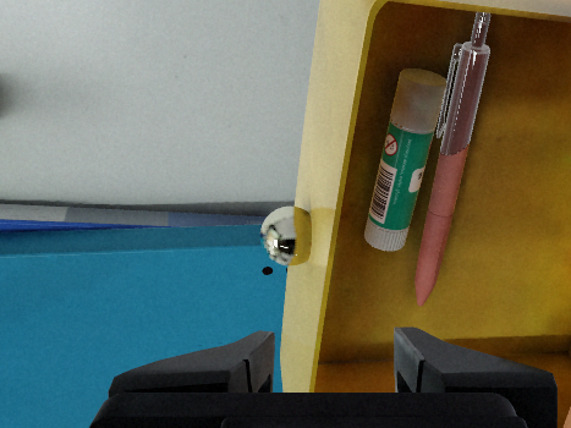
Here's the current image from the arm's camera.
(1) If we only count the gripper's forward direction, how far is the blue folder at (66, 218) from the fingertips (millimetres)? Reply in plain English.
Solution: The approach-axis offset between the TCP and the blue folder at (66, 218) is 197 millimeters.
(2) Need the left-right offset of the glue stick at (386, 234) wrt the fingertips. (in millimetres) Reply in plain English.
Solution: The lateral move that lines the hand up with the glue stick at (386, 234) is 21 millimeters right.
(3) Estimate the straight-line distance from the gripper tips to the point at (526, 217). (in millimetres) Reply in plain English.
Solution: The distance from the fingertips to the point at (526, 217) is 173 millimeters.
(4) how far is the point at (38, 49) in front of gripper along the direction its pointing
(in millimetres) Reply in plain English.
Solution: Projected onto the approach axis, the distance from the fingertips to the point at (38, 49) comes to 186 millimeters.
(5) Compute the distance along the gripper's forward axis from the finger tips to the glue stick at (386, 234). (in millimetres) Reply in plain English.
Solution: For the fingertips to be even with the glue stick at (386, 234), the arm must advance 114 millimeters.
(6) if the hand moves 87 millimeters straight ahead, does it still fall short of the point at (390, 242)
Answer yes or no.
Solution: yes
